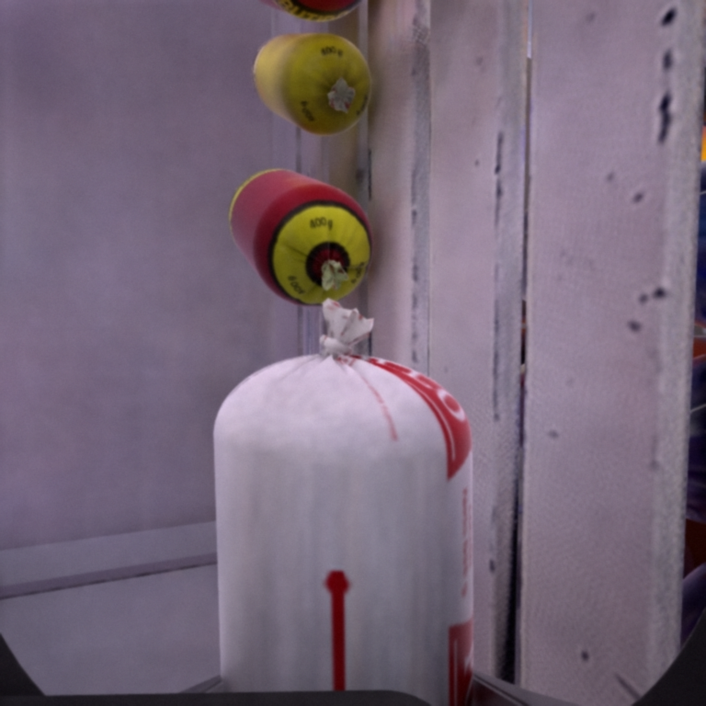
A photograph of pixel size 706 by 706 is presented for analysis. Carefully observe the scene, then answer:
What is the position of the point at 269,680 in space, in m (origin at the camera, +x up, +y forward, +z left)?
(-0.066, 0.107, 0.017)

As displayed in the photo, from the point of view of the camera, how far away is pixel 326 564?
0.332 feet

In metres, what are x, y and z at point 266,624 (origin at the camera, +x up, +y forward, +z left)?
(-0.055, 0.106, 0.017)

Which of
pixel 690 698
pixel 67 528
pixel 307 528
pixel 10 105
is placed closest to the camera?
pixel 690 698

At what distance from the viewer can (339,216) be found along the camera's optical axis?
0.825 feet

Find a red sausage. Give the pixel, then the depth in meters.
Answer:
[321, 256], 0.249 meters

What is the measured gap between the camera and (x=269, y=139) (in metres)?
0.52

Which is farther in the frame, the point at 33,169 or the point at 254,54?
the point at 254,54

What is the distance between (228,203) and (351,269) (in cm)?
29.1

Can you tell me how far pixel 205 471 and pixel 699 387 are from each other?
1.381 feet

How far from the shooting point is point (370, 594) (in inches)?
3.99

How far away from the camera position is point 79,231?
0.46 m

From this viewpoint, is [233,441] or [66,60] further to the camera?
[66,60]

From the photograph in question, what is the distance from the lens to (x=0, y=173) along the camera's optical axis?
0.44 metres

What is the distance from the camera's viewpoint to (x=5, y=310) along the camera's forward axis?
17.60 inches

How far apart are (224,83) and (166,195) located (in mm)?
120

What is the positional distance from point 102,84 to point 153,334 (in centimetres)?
22.1

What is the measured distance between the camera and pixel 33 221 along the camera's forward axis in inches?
17.71

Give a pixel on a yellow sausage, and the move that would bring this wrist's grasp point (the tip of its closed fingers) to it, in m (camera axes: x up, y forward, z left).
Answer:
(292, 85), offset (0.216, 0.114, 0.027)

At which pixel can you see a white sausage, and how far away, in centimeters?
(394, 519), 10.2 centimeters
